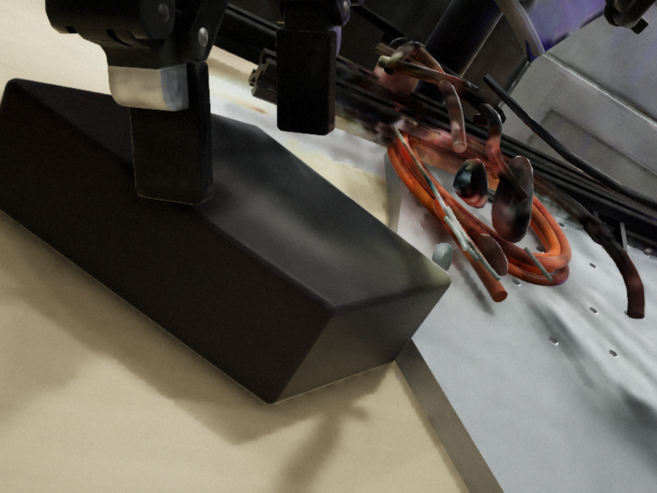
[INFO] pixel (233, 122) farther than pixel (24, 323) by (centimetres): 6.4
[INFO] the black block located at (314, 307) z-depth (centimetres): 22.8
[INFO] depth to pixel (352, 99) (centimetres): 41.6
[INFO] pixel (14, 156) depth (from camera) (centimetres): 24.7
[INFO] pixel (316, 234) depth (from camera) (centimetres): 25.7
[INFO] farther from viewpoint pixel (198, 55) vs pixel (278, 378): pixel (278, 378)
